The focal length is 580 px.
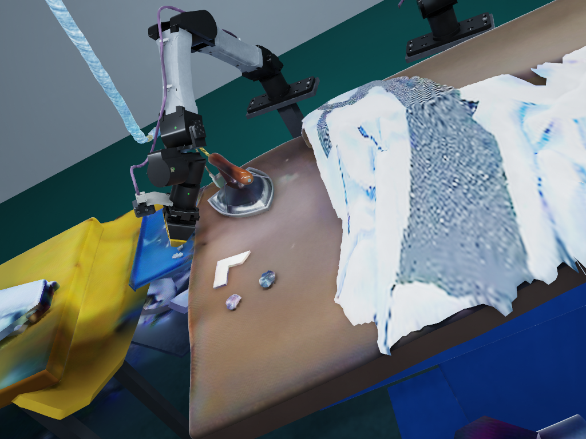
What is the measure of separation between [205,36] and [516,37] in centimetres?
62.7

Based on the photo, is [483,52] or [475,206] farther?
[483,52]

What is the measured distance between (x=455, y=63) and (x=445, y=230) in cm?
38.3

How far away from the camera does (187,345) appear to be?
1549mm

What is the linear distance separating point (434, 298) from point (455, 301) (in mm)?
31

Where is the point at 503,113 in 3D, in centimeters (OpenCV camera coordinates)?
(34.6, -17.5, 95.2)

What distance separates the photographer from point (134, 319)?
1240mm

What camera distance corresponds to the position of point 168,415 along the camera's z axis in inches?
65.49

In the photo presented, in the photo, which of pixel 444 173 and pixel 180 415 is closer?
pixel 444 173

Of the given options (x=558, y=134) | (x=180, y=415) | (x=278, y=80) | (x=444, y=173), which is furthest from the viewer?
(x=180, y=415)

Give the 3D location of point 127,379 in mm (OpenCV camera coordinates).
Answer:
(-446, 434, 1561)

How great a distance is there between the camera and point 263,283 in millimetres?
1032

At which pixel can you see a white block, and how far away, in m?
(220,278), 1.112 m

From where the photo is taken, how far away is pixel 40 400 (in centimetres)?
109.9

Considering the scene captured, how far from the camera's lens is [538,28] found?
1059mm

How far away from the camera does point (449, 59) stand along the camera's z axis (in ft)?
3.70

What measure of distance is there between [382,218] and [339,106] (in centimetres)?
32.6

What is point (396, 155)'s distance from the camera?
1026 mm

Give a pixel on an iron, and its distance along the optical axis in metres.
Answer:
[248,190], 1.253 metres
